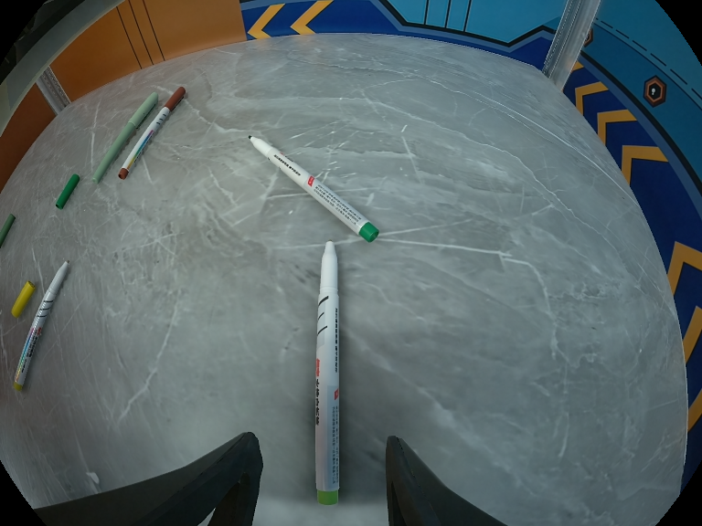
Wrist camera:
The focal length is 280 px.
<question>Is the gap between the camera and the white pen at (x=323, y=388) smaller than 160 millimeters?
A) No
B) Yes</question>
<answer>B)</answer>
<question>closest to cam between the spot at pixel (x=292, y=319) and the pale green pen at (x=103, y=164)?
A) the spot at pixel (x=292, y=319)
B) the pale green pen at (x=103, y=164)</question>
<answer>A)</answer>
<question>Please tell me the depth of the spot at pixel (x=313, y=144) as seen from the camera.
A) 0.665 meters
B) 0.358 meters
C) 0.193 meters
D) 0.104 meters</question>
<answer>C)</answer>
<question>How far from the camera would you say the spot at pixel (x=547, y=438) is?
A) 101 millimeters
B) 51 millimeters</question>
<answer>A)</answer>
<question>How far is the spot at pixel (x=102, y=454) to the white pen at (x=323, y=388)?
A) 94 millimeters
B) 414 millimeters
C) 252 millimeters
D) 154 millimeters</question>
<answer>D)</answer>
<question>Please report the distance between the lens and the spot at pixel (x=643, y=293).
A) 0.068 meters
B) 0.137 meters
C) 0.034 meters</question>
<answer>B)</answer>
